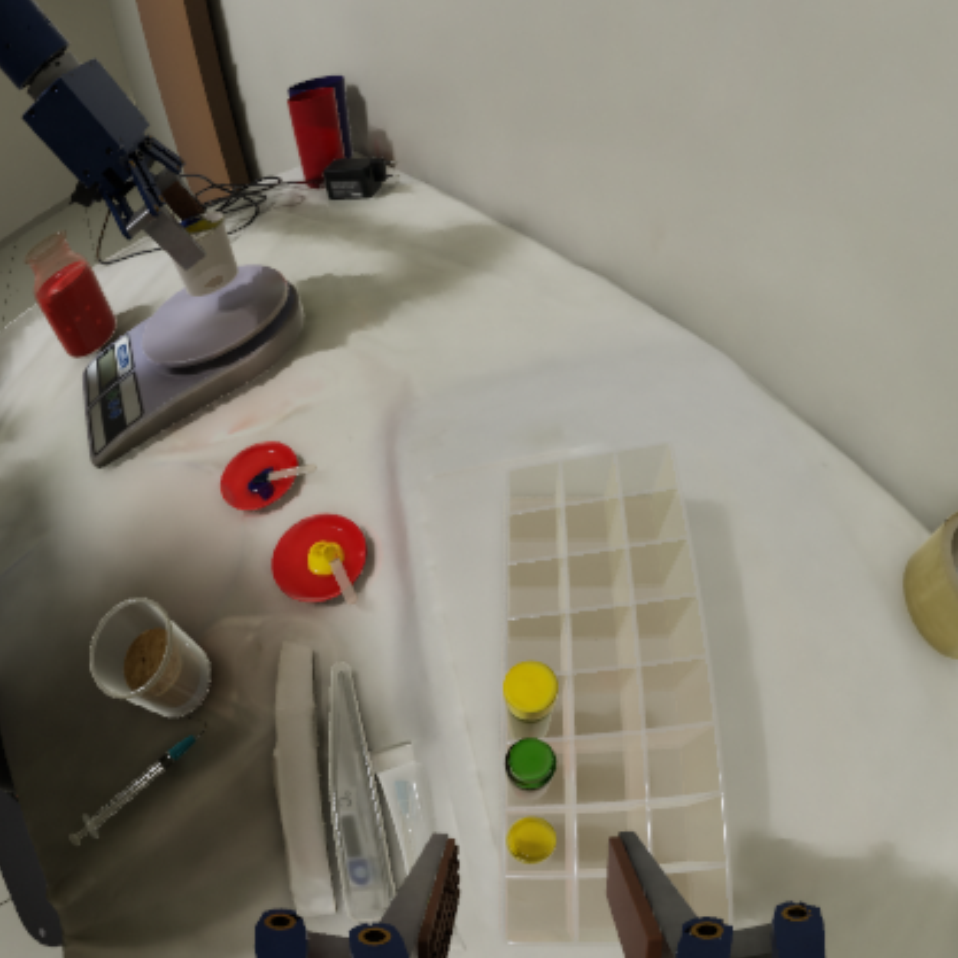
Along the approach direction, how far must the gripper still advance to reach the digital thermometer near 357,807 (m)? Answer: about 0.111 metres
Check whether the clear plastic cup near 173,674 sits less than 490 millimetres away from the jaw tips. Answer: yes
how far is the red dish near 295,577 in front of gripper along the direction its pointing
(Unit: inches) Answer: about 7.0 inches
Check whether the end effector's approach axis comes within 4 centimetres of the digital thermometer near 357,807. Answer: no
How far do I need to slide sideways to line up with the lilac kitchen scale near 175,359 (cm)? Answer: 28.2 centimetres to the left
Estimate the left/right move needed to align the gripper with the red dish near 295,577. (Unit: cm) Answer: 14.1 centimetres to the left
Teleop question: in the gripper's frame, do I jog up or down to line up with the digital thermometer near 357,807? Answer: down
